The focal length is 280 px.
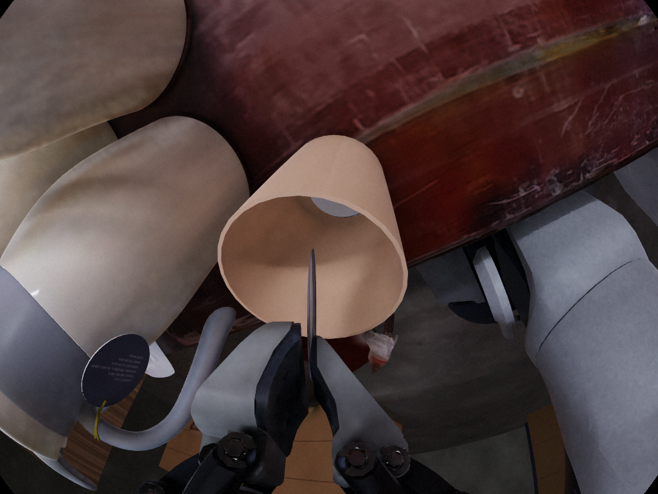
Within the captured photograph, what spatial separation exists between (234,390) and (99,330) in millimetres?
100

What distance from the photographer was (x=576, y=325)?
0.201 metres

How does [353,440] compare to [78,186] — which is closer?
[353,440]

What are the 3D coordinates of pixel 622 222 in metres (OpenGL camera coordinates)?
(0.362, 0.030, -0.199)

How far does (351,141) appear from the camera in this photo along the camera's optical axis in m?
0.186

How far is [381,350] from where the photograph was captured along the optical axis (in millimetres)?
762

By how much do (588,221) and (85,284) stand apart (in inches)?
17.90

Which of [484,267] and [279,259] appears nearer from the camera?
[279,259]

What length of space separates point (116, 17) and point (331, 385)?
0.707 ft

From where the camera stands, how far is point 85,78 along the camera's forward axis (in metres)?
0.092

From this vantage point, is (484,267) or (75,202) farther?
(484,267)

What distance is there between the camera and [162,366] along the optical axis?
0.522 m

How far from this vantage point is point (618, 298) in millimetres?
166

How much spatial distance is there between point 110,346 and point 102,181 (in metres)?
0.087

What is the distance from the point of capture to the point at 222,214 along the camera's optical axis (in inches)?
7.58

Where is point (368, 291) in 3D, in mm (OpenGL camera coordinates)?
(24, -27, -164)

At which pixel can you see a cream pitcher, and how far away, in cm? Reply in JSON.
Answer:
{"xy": [62, 285], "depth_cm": 8.3}

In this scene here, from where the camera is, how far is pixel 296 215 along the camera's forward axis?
0.741 ft
